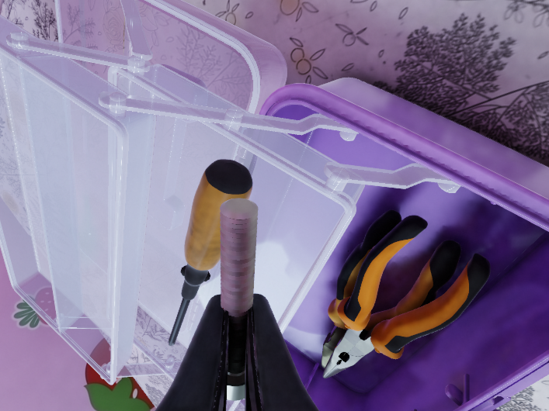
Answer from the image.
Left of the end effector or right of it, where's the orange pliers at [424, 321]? Right
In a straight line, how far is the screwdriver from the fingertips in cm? 7.2 centimetres
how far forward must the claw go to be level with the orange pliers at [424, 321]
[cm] 6.2 centimetres
